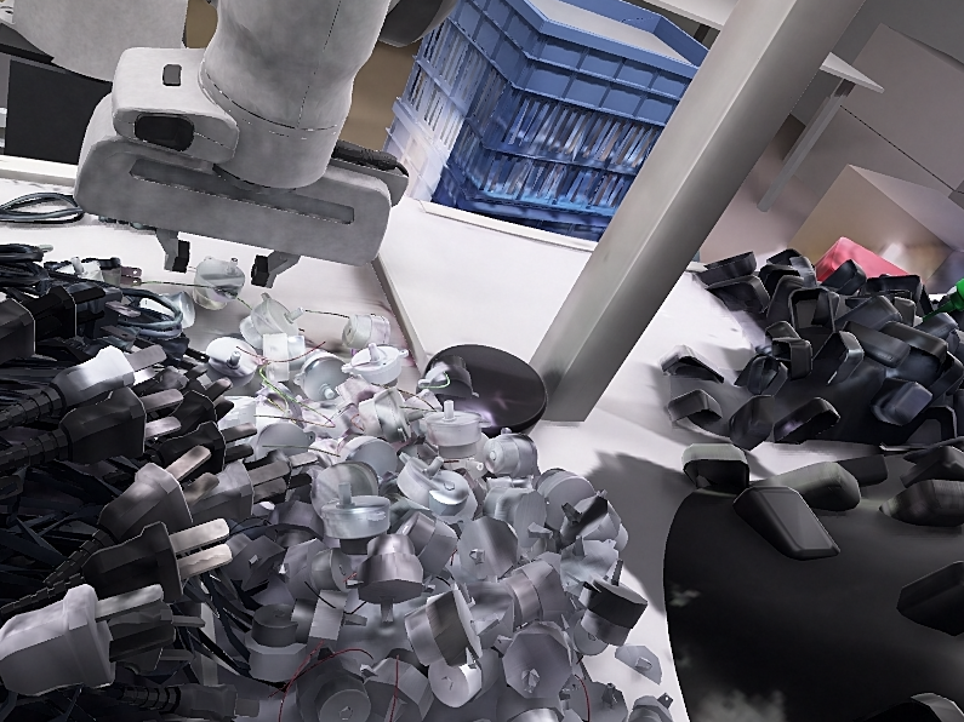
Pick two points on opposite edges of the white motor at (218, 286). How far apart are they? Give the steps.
Actual size ≈ 3.7 cm
Edges: (216, 309), (221, 260)
Apparent size = √((221 - 216)² + (309 - 260)²) = 49 px
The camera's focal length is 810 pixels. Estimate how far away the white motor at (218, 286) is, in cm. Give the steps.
Distance = focal length · actual size / apparent size = 810 · 3.7 / 49 = 61.2 cm
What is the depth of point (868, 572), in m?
0.591
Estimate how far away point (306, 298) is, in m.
0.664
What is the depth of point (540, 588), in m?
0.397
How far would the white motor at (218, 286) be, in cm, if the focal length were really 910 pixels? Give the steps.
Distance = focal length · actual size / apparent size = 910 · 3.7 / 49 = 68.7 cm
